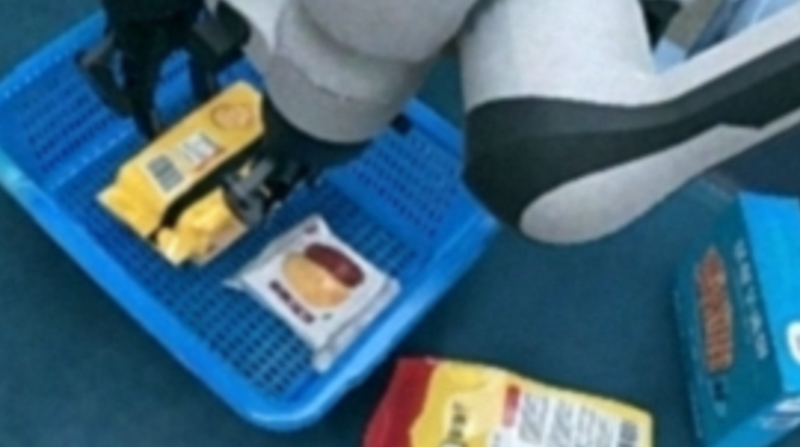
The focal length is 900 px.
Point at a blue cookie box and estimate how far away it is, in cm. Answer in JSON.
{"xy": [765, 359], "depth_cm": 59.8}
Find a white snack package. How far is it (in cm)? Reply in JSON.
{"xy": [330, 273], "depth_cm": 65.8}
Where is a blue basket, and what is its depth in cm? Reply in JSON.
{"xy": [4, 143], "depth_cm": 61.2}
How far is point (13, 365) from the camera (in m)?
0.595
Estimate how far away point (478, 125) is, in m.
0.406
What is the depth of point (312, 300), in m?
0.646
